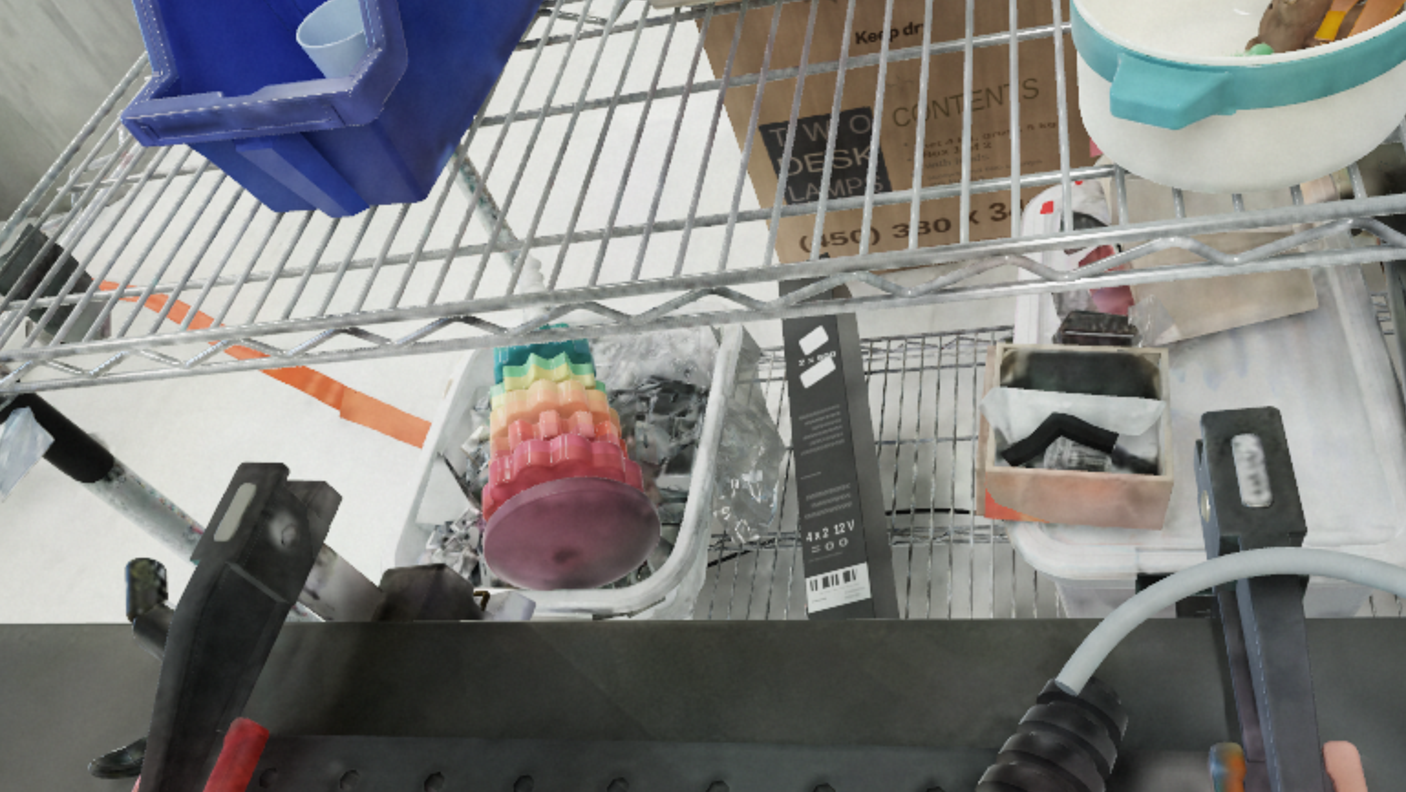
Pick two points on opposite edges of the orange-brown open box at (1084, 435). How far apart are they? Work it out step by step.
Real span ≈ 13.9 cm
Edge pixels: (978, 432), (1171, 439)
Span in pixels = √((1171 − 978)² + (439 − 432)²) = 193 px
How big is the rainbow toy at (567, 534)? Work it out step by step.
Real span ≈ 15.4 cm
Edge pixels: (483, 534), (661, 534)
Span in pixels = 661 − 483 = 178 px
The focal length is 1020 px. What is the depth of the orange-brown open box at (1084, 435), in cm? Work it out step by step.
Distance = focal length × real span ÷ span in pixels = 1020 × 13.9 ÷ 193 = 73.5 cm
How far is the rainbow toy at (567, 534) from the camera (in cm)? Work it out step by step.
Distance = focal length × real span ÷ span in pixels = 1020 × 15.4 ÷ 178 = 88.2 cm
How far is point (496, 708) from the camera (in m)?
0.282
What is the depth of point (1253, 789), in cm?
20.3
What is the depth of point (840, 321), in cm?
107.5
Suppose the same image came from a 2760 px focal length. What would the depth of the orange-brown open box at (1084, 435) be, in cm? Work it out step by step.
Distance = focal length × real span ÷ span in pixels = 2760 × 13.9 ÷ 193 = 198.8 cm
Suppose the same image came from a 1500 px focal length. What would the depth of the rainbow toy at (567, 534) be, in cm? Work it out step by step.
Distance = focal length × real span ÷ span in pixels = 1500 × 15.4 ÷ 178 = 129.8 cm
